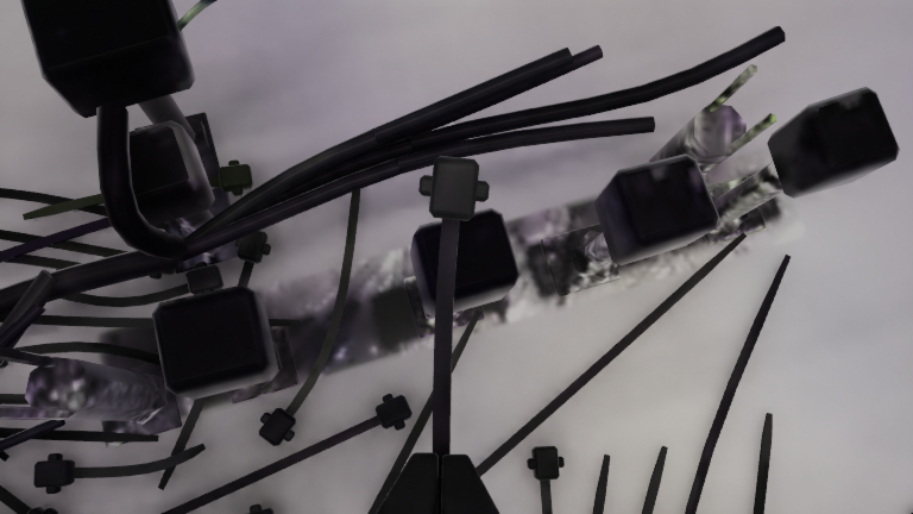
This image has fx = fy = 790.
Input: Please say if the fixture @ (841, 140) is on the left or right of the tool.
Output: Right.
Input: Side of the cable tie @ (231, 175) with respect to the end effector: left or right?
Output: Left.
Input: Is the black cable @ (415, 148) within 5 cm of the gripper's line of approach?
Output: Yes.
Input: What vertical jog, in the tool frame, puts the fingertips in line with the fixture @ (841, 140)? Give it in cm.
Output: Up 2.7 cm.
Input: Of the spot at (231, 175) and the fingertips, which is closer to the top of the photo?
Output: The spot at (231, 175).
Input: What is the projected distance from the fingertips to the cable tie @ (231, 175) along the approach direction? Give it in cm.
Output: ~12.8 cm.
